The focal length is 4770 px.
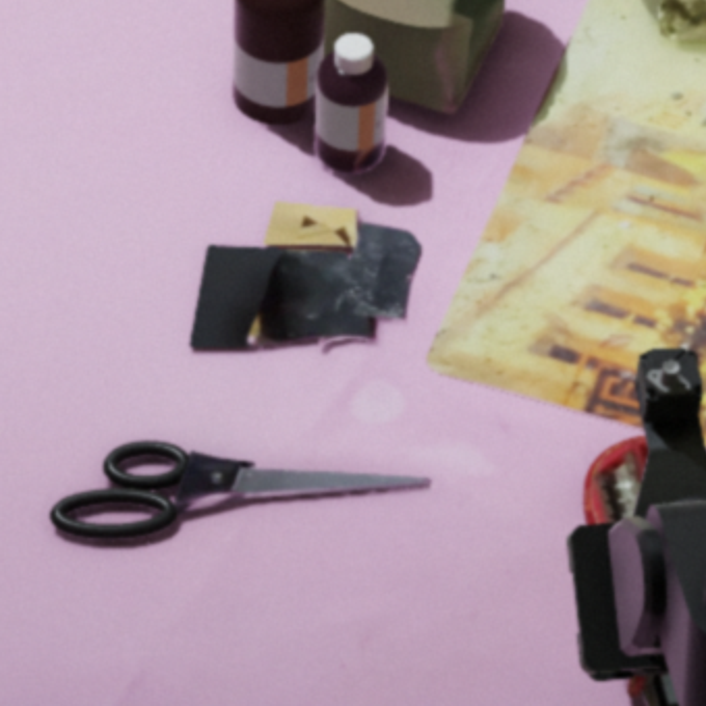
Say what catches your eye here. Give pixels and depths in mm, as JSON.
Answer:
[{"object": "black-handled scissors", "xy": [221, 478], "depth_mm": 2259}, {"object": "small dark purple bottle", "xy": [349, 117], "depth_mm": 2372}, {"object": "large black sandpaper", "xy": [287, 300], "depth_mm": 2343}]

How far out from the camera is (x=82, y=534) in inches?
88.06

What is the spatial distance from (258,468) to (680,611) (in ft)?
1.172

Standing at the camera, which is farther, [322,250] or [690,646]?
[322,250]

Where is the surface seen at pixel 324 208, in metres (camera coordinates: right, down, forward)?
(-0.014, -0.072, 2.384)

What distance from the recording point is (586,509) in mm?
2223

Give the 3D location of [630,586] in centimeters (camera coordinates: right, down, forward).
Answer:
(11.8, 9.9, 202.5)

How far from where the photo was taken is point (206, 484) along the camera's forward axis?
2256 mm

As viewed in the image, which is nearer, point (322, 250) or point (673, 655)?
point (673, 655)

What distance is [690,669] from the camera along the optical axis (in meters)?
1.957

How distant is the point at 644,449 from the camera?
7.362ft

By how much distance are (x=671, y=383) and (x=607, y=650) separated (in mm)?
121

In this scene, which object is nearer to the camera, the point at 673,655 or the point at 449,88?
the point at 673,655

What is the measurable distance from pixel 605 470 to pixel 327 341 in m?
0.170

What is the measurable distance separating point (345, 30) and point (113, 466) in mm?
287

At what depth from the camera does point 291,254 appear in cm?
236.4

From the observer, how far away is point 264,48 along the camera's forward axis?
7.834 feet

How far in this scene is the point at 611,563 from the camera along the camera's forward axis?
2.067 m
